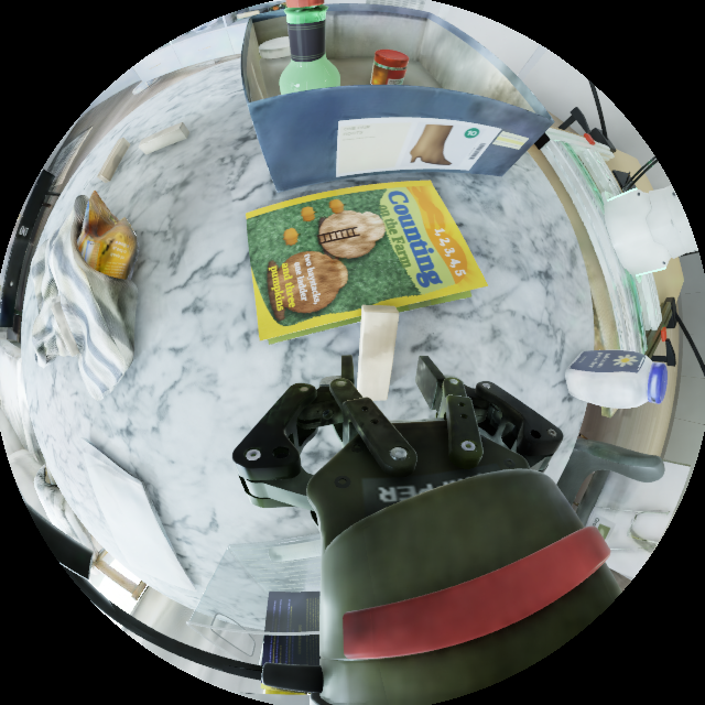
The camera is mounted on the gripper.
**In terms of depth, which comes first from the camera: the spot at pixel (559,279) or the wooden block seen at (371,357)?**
the wooden block seen at (371,357)

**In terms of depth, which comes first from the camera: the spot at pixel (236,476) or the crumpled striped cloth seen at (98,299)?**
the crumpled striped cloth seen at (98,299)

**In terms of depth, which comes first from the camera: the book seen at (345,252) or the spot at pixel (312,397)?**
the spot at pixel (312,397)

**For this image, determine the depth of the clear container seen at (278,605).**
0.121 m

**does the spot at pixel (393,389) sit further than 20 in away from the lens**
nope

